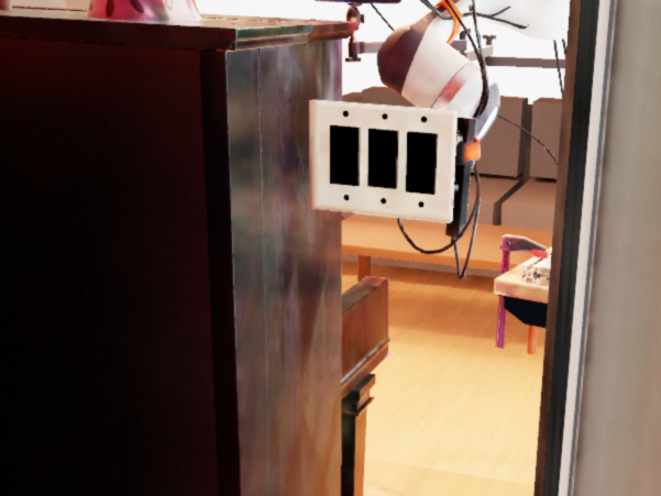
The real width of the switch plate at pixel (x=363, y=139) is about 17.3 cm.
